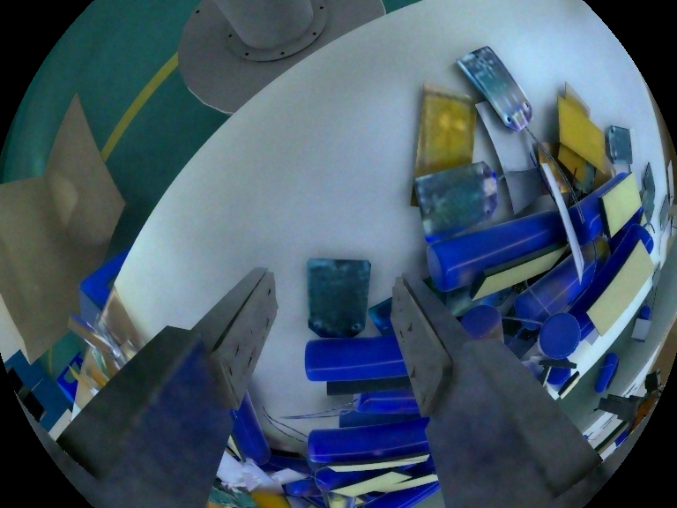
**From the camera, how far is the dark teal board near (343, 291)? Report lengths in centimetres. Round it. Reply in plain English.**
Roughly 10cm from the viewpoint.

**Along the viewing direction, how far away is the battery near (505, 254)? Report lengths in centimetres. Round it. Reply in plain English.**
Depth: 7cm.

**Measure how far the battery near (505, 254) and the dark teal board near (343, 291) are from each other. Report lengths in centimetres. Round it. Reply in plain English.**
It's about 6cm.

**Could you check which is nearer to the camera, pixel (501, 268) or pixel (203, 377)? Reply in plain English.**
Pixel (203, 377).

**Now determine: pixel (190, 116) or pixel (111, 370), which is farther from the camera? Reply in plain English.**
pixel (190, 116)

**How far apart are pixel (111, 370) and pixel (446, 54) in real space, point to point? Report lengths in centimetres. Round it. Reply in plain English.**
About 27cm, straight-line.

